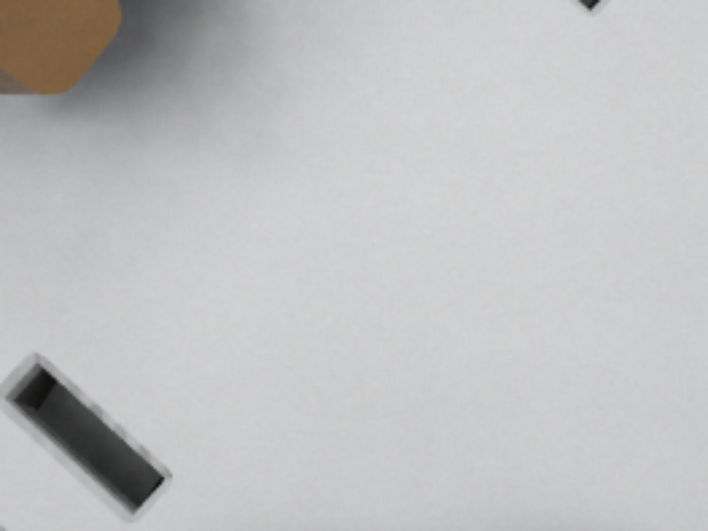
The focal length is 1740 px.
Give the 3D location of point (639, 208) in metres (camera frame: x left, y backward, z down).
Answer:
(-0.012, -0.074, -0.002)

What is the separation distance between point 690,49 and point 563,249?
10mm

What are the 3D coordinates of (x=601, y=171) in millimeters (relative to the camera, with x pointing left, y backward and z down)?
(-11, -74, -4)

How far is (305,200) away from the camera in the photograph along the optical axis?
74 mm

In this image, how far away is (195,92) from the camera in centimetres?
7.5

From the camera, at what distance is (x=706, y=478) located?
72 millimetres

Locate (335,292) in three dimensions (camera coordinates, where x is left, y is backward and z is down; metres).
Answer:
(0.001, -0.074, 0.001)

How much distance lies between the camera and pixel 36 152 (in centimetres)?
7.5

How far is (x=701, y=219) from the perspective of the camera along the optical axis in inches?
2.91

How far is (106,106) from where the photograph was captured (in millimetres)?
75

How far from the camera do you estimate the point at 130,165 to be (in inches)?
2.95

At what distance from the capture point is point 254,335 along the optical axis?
2.90 inches

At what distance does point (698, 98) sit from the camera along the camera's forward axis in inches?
2.94
